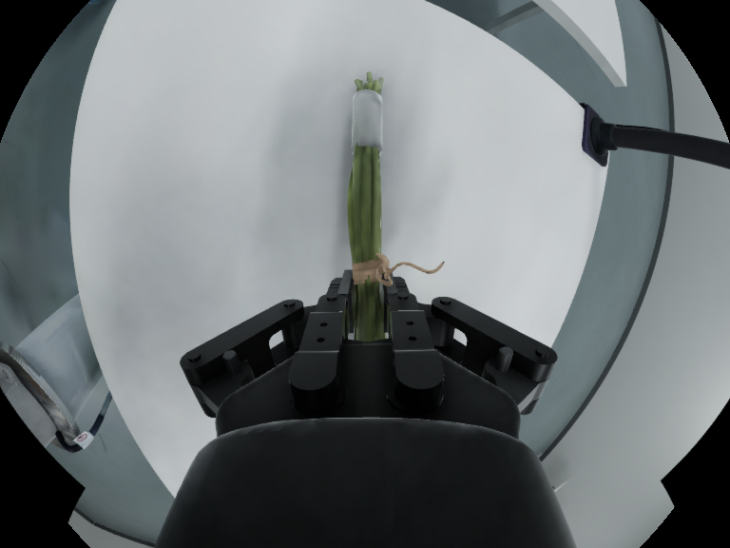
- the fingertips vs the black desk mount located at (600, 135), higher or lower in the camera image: lower
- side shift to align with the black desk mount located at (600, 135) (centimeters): right: 28.9
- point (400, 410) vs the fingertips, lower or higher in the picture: lower
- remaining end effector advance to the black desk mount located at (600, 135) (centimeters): 11.5
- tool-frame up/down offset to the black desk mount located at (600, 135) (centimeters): up: 15.1
